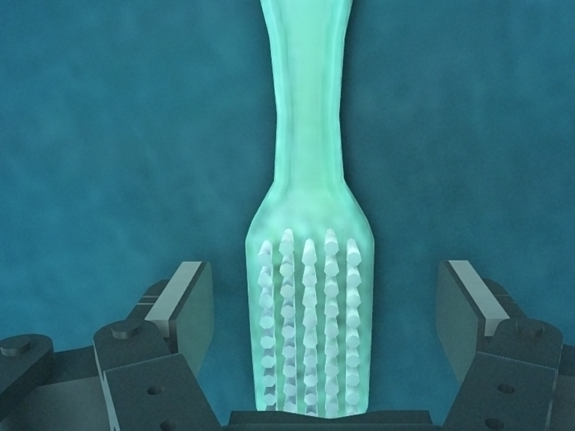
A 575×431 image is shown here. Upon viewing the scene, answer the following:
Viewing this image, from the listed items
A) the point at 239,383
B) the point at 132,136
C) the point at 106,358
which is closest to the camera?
the point at 106,358

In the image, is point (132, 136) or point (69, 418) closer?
point (69, 418)

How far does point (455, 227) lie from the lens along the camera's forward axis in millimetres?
164

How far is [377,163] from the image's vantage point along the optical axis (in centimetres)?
16.0

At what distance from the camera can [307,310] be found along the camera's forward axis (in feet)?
0.508

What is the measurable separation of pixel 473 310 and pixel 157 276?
3.76 inches

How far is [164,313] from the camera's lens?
0.398ft

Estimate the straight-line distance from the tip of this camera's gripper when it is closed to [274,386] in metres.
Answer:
0.032

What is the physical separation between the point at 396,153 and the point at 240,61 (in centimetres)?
5.0

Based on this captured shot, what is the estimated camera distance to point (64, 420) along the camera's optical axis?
0.107m

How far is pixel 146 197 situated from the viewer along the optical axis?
0.166 metres

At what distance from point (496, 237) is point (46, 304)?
137 mm

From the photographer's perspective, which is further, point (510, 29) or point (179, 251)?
point (179, 251)

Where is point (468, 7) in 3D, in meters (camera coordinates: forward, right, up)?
(0.147, 0.048, 0.055)

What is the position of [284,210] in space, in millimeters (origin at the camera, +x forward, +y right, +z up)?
(156, -1, 1)

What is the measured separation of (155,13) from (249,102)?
0.110 feet

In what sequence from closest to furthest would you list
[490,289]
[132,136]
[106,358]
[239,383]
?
[106,358]
[490,289]
[132,136]
[239,383]

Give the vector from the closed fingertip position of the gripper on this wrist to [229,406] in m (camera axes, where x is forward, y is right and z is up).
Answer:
(0.031, -0.029, -0.040)

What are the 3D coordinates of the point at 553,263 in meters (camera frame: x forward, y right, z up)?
(0.166, 0.080, -0.014)

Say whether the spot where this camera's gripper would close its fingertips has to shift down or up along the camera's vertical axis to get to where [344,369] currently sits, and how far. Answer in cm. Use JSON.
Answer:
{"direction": "down", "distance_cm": 2.4}

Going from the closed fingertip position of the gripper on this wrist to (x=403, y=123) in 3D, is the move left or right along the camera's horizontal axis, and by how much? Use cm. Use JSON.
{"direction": "right", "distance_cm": 2.2}

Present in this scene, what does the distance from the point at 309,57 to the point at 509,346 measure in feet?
0.280

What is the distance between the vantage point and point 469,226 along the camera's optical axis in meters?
0.164

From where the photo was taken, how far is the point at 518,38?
14.8 cm

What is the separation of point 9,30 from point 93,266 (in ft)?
0.226

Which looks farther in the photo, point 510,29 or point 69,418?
point 510,29

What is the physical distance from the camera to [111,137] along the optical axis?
0.530ft
